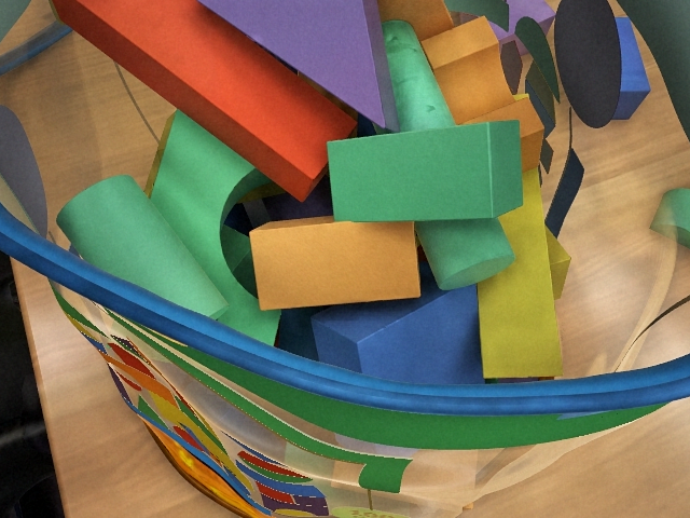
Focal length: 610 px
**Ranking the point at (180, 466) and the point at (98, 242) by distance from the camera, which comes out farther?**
the point at (180, 466)

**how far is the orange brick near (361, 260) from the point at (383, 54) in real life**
~0.093 metres

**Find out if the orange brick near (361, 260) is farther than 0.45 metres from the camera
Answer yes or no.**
no

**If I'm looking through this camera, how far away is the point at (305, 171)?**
~0.271 metres

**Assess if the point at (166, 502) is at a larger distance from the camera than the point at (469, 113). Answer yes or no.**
yes

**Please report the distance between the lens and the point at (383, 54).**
~0.273 metres

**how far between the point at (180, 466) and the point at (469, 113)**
~0.273 metres

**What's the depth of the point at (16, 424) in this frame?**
~0.875 metres

